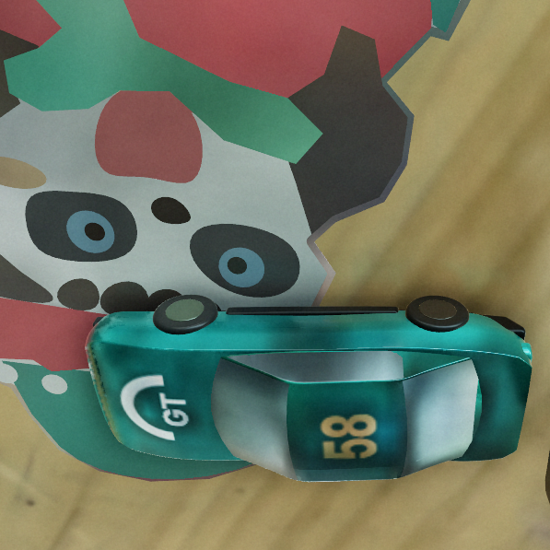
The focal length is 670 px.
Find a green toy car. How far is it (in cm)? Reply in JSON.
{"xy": [350, 409], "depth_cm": 9.7}
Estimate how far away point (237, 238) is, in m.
0.104
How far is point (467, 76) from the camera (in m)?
0.090
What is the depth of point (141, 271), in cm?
10.8
